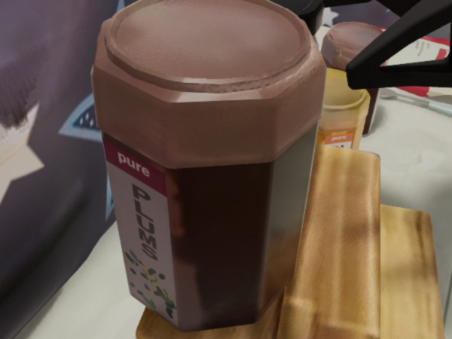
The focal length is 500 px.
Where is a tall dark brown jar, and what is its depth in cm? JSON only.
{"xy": [216, 240], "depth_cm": 15.6}
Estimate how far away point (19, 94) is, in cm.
25.7
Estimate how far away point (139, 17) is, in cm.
15.3
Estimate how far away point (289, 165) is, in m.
0.15
